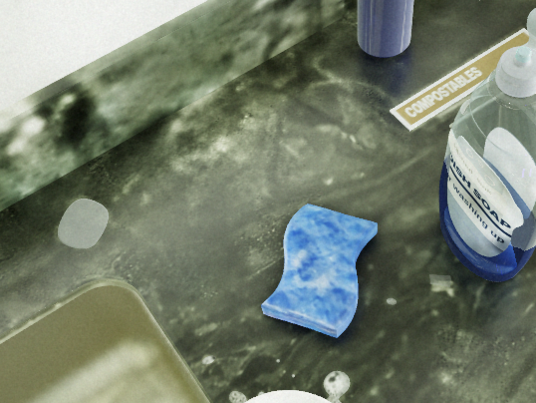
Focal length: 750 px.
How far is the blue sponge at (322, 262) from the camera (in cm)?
69.4
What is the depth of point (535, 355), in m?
0.614
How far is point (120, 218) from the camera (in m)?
0.718
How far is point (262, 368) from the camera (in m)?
0.628
